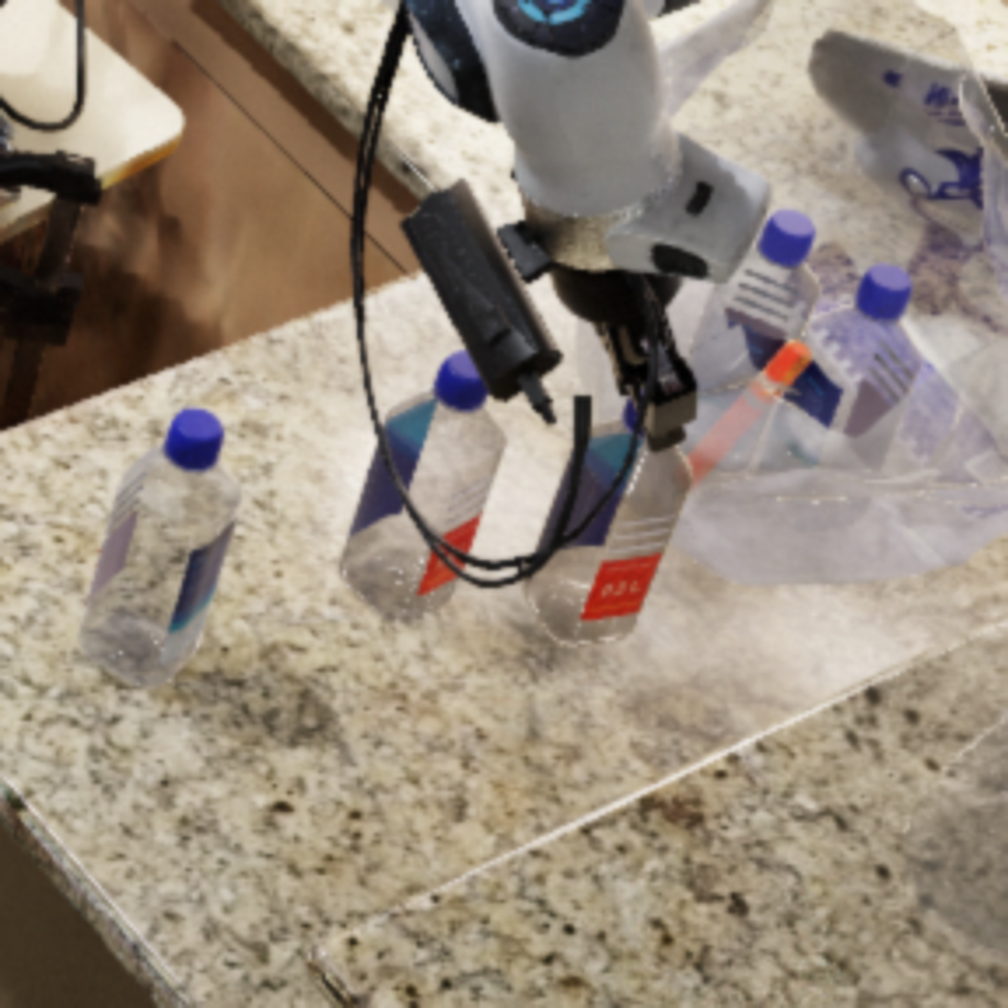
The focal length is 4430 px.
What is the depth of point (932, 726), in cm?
246.3
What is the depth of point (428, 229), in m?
2.415
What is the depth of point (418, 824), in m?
2.497
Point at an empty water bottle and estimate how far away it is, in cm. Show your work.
Position in the image: (183, 530)
Endpoints: (98, 550), (216, 583)
Size in pixels = sqrt((216 - 98)^2 + (583 - 550)^2) = 123 px
Physical size: about 7.1 cm
Depth = focal length * physical size / size in pixels = 4430 * 7.1 / 123 = 255.7 cm
